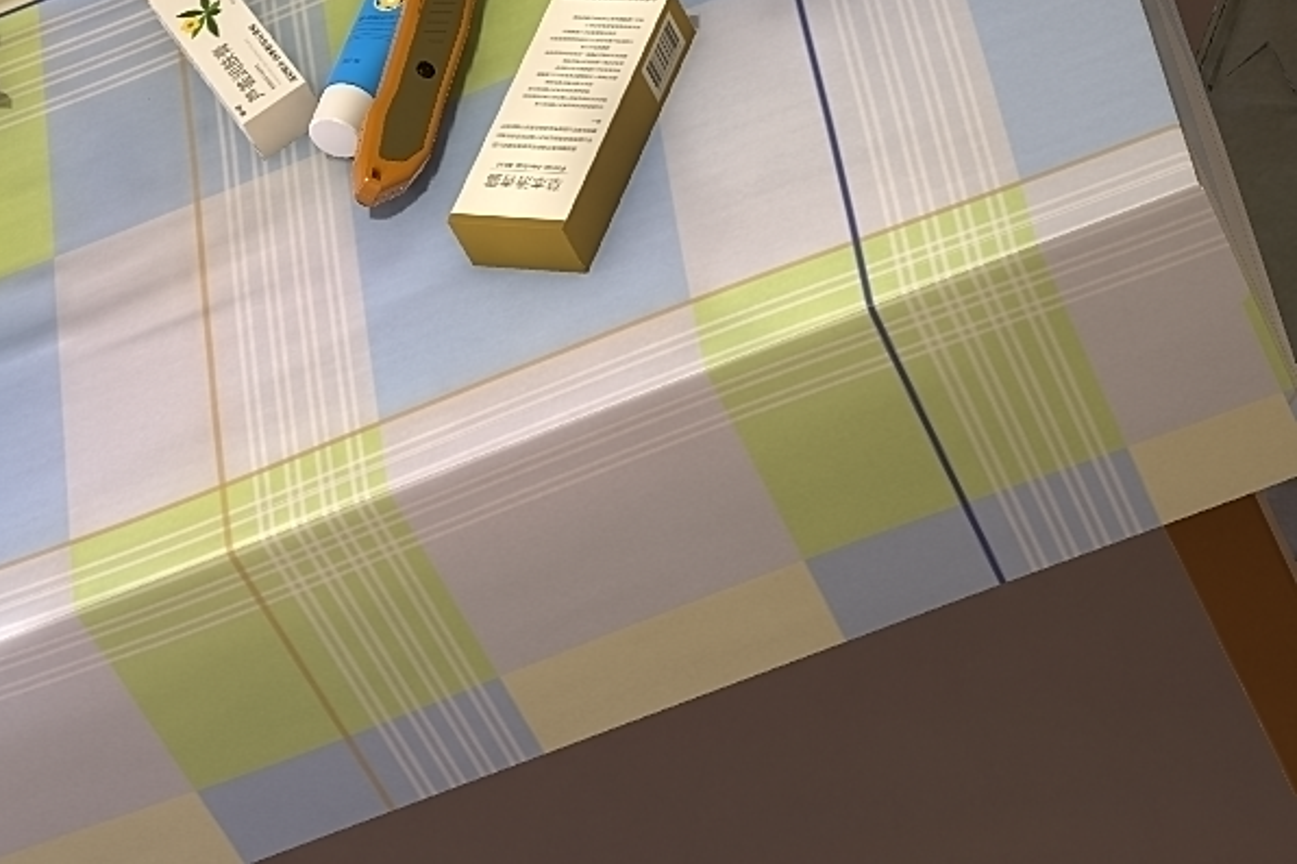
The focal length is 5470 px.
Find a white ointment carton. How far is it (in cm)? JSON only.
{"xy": [260, 75], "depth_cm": 256.6}
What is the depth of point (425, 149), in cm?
250.6
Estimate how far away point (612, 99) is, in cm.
245.6
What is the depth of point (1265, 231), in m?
2.893
